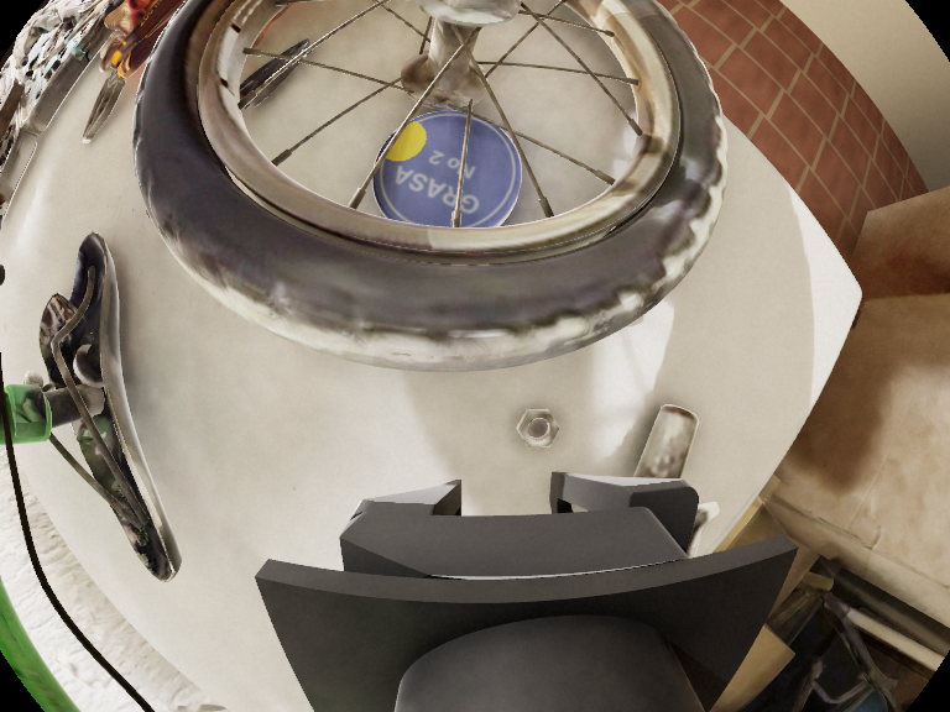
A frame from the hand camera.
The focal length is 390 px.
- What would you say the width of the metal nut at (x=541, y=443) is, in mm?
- Something like 21 mm.
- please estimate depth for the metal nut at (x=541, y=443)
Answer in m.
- 0.184 m, roughly.
